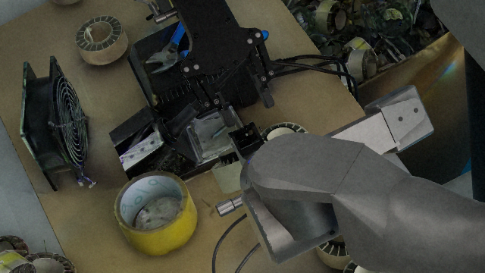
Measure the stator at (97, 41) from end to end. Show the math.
True size: about 6.6 cm
Edges: (79, 51), (123, 29)
Apparent size = sqrt((123 - 79)^2 + (51 - 29)^2) = 49 px
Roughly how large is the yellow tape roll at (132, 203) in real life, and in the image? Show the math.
True size: about 9.9 cm
Edges: (137, 176), (174, 250)
Apparent size = sqrt((174 - 137)^2 + (250 - 176)^2) = 83 px
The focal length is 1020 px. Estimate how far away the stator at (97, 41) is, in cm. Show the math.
Depth = focal length * true size / apparent size = 1020 * 6.6 / 49 = 137.4 cm
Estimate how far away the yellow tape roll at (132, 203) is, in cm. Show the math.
Depth = focal length * true size / apparent size = 1020 * 9.9 / 83 = 121.7 cm
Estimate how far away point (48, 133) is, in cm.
120.8
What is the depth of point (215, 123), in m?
1.27
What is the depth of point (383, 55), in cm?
186.6
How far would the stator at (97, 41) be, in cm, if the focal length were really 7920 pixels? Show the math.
Depth = focal length * true size / apparent size = 7920 * 6.6 / 49 = 1066.8 cm
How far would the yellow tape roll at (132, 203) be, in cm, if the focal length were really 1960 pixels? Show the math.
Depth = focal length * true size / apparent size = 1960 * 9.9 / 83 = 233.8 cm
